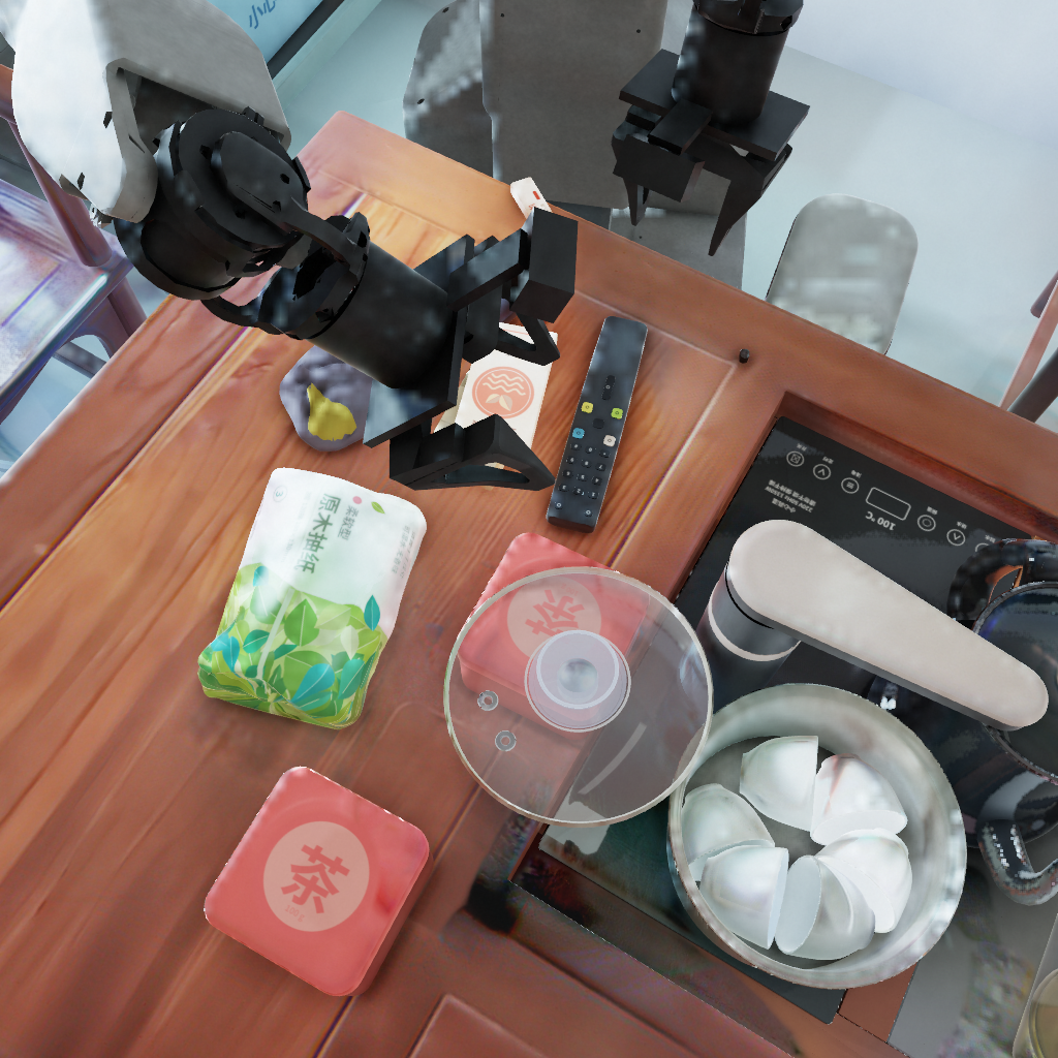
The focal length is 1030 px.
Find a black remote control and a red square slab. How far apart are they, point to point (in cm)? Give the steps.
Black remote control: at (595, 400), depth ≈ 75.3 cm
Red square slab: at (292, 875), depth ≈ 55.9 cm
Offset in the image plane ≈ 33.4 cm
Depth offset = 75.3 - 55.9 = 19.4 cm
Distance = sqrt(offset in the image plane^2 + depth offset^2) = sqrt(33.4^2 + 19.4^2) = 38.6 cm
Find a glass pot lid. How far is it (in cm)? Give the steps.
Pixel: (550, 662)
Edges: (443, 696), (713, 696)
Size in pixels = 713 - 443 = 270 px
True size ≈ 15.6 cm
Distance = focal length * true size / size in pixels = 1030 * 15.6 / 270 = 59.5 cm
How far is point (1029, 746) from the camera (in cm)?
54.3
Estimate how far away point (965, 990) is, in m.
0.626
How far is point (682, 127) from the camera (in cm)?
57.4
